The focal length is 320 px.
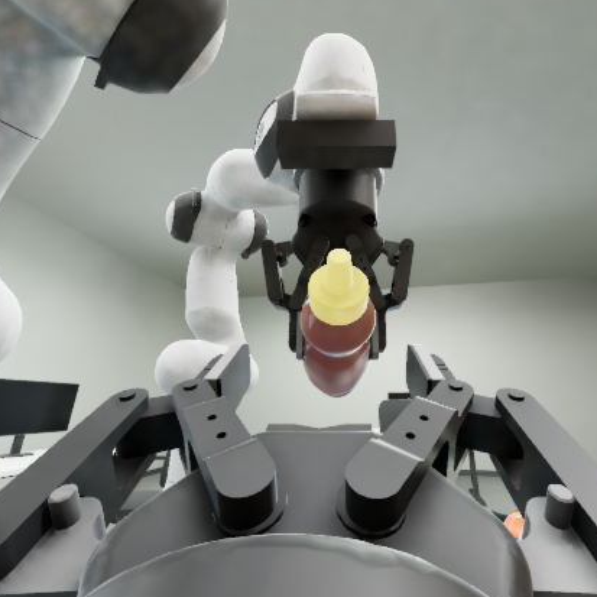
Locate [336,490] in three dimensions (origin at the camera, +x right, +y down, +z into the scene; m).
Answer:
(0.012, 0.042, 0.074)

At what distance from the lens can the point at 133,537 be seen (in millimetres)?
71

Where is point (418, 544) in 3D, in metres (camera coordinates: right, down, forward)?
(0.025, 0.045, 0.060)

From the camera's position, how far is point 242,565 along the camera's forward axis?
1.38 inches

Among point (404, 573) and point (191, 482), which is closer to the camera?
point (404, 573)

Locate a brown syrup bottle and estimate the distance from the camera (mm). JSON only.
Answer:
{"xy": [349, 346], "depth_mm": 217}

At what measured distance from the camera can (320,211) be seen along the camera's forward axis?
274 mm

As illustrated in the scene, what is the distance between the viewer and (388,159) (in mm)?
236

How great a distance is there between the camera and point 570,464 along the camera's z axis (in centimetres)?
7.0

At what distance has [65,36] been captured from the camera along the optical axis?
215 mm

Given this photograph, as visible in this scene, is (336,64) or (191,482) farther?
(336,64)

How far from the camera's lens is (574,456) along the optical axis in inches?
2.84

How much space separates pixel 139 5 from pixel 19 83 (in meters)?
0.12

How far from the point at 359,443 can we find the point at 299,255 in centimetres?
21.4

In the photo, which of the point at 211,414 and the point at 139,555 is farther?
the point at 211,414

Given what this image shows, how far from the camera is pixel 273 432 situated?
0.314 feet

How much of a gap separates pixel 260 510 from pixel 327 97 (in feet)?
0.84
